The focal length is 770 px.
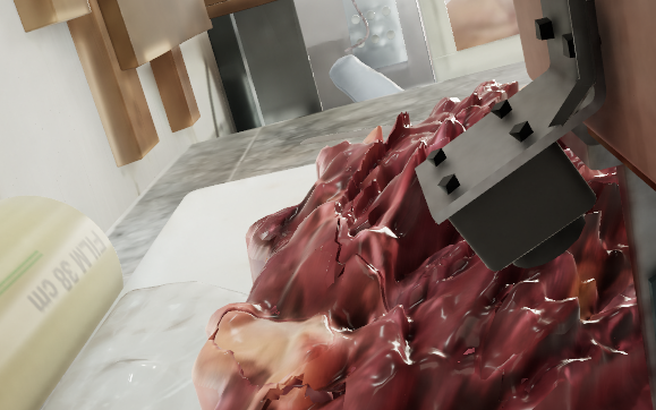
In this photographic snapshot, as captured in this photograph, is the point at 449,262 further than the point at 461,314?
Yes

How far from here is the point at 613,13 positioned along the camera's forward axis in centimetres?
12.2

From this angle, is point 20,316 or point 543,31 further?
point 20,316

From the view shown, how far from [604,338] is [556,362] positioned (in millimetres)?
25

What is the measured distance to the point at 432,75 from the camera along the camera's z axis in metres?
1.837

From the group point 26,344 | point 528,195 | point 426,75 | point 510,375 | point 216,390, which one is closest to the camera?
point 528,195

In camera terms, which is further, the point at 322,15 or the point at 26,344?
the point at 322,15

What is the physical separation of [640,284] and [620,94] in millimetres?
72

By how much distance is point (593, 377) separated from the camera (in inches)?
8.56

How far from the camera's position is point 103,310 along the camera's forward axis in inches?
16.04

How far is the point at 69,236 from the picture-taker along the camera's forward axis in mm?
401

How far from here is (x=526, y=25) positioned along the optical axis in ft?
0.605

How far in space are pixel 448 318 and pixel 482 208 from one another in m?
0.096

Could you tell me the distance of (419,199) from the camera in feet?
0.824

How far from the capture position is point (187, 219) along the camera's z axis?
0.512 meters

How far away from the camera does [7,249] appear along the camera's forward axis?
0.360 metres

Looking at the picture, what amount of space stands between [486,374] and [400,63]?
167.7 centimetres

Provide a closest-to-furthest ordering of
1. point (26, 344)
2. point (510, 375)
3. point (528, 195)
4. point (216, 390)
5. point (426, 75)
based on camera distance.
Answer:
point (528, 195), point (510, 375), point (216, 390), point (26, 344), point (426, 75)

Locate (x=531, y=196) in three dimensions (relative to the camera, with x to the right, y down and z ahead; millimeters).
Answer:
(37, -2, 140)

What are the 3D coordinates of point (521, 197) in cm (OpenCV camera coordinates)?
(3.5, -0.1, 14.0)

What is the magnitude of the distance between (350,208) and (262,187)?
275mm

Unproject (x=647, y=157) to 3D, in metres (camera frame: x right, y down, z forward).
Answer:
(0.051, -0.008, 0.124)

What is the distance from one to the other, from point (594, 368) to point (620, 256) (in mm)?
46
